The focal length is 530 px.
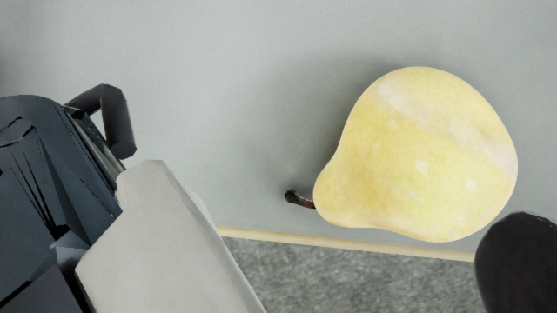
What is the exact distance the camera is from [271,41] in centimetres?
22.3

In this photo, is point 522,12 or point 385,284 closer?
point 522,12

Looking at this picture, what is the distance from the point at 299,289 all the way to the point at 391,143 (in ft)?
4.079

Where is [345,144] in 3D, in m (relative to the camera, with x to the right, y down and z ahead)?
(0.026, -0.005, 0.205)

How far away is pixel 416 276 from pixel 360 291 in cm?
14.9

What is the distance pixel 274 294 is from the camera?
1380 mm

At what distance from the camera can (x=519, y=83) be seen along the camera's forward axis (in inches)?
9.51

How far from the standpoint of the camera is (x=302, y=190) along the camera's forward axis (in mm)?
263

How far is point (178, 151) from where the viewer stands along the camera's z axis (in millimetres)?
247

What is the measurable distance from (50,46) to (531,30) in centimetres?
20.2

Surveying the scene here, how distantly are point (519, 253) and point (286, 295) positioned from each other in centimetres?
131.4

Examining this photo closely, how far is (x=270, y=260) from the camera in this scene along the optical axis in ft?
4.329

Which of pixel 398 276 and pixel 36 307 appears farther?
pixel 398 276

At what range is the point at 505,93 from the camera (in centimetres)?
24.4

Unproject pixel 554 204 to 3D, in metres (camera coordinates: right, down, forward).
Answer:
(0.145, 0.025, 0.279)

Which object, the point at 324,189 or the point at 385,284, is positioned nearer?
the point at 324,189

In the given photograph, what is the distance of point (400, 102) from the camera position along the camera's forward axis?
0.189 m
